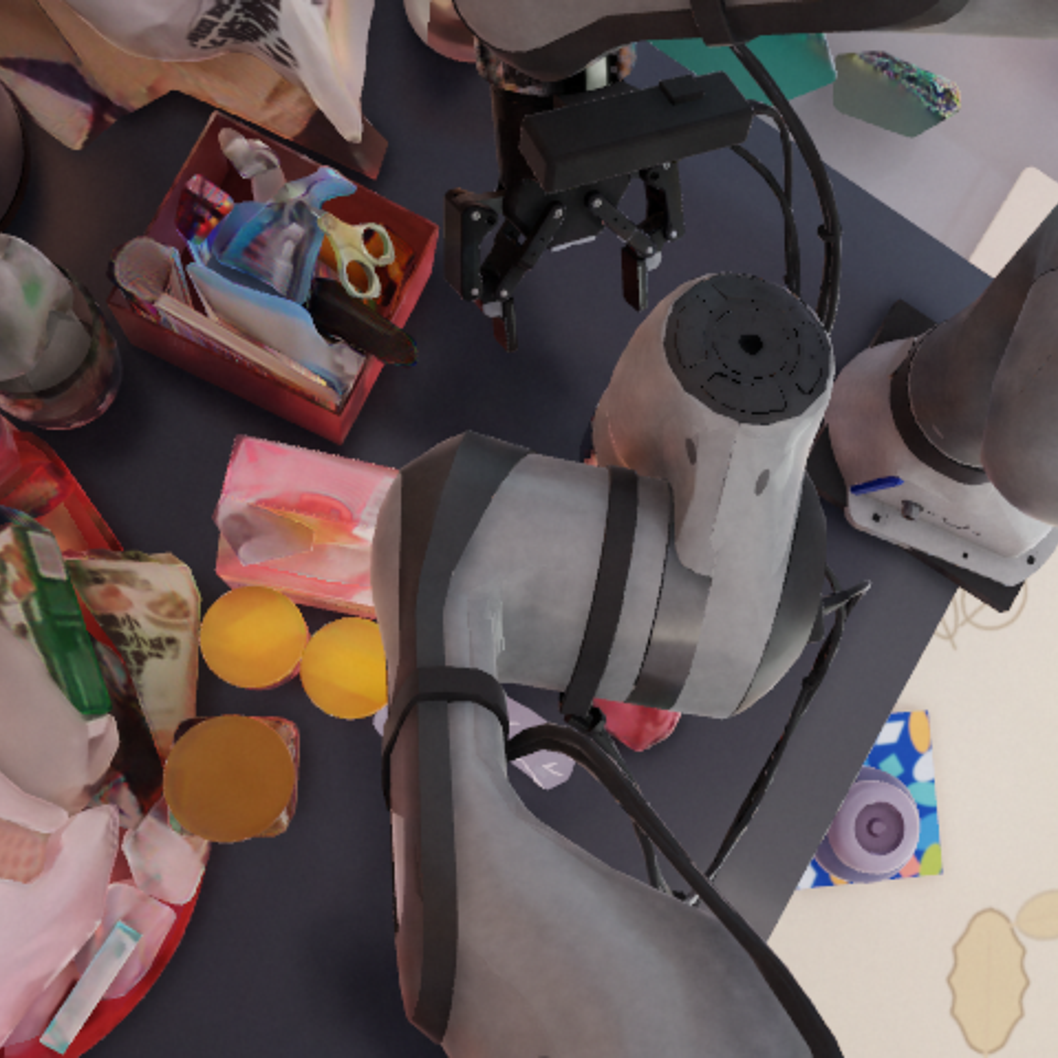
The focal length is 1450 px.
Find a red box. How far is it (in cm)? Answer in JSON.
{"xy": [197, 353], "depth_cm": 96.9}
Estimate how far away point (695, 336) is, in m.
0.563
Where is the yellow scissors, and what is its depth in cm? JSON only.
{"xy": [349, 250], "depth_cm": 96.0}
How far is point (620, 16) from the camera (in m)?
0.604
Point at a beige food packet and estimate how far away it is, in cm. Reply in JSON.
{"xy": [157, 596], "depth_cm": 94.7}
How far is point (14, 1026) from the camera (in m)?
0.929
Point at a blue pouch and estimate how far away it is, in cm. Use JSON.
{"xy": [289, 241], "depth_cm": 95.4}
